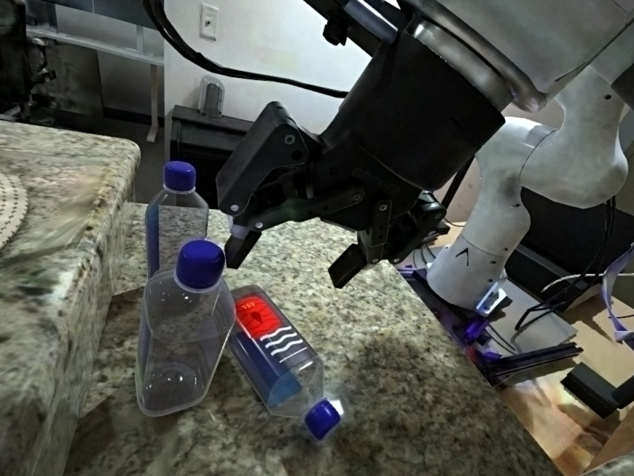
Prompt: Could you estimate how far the transparent domed cylinder at (215, 108) is from the camera?
Response: 1.458 metres

Prompt: Estimate the distance between the camera and pixel (25, 281).
Response: 0.221 metres

Prompt: Find the depth of pixel (225, 396).
Response: 0.305 metres

Prompt: How far into the scene is the clear bottle at (194, 333), counting from the camera?
Response: 0.207 metres

Prompt: How much distance separates the camera from pixel (240, 205)?
Response: 0.162 metres

Prompt: Pixel (492, 176) is how far from the camera?
Response: 0.601 metres

Prompt: I'm wondering how far the transparent domed cylinder at (215, 108) is from pixel (140, 418).
Response: 1.455 metres

